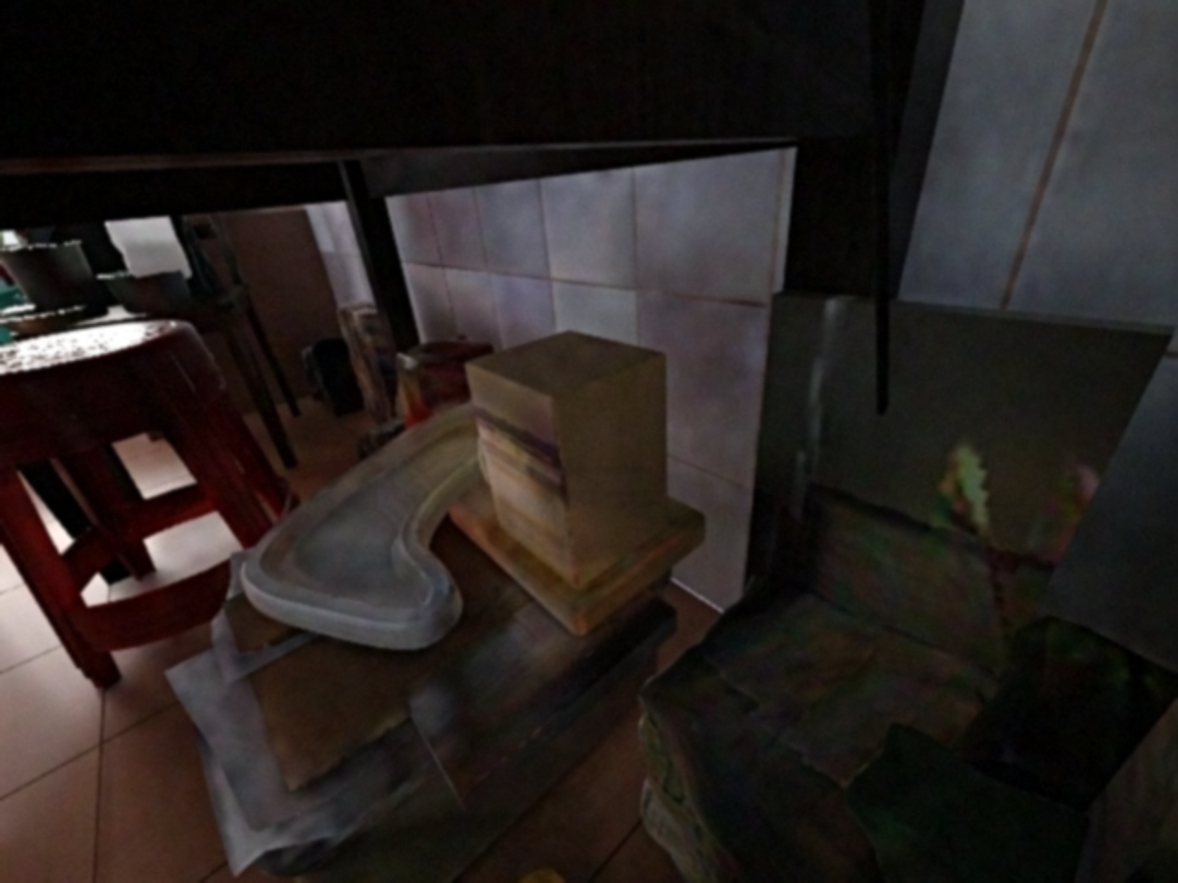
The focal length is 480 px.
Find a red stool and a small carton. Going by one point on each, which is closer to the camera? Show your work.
Red stool: at (96, 403), depth ≈ 63.3 cm
Small carton: at (569, 414), depth ≈ 35.6 cm
Compare the depths: 35.6 < 63.3
Closer: small carton
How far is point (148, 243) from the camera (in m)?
1.029
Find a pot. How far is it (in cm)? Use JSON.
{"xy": [127, 293], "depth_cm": 107.9}
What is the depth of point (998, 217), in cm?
36.9
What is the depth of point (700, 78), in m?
0.201
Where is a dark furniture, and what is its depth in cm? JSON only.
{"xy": [229, 308], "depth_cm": 116.7}
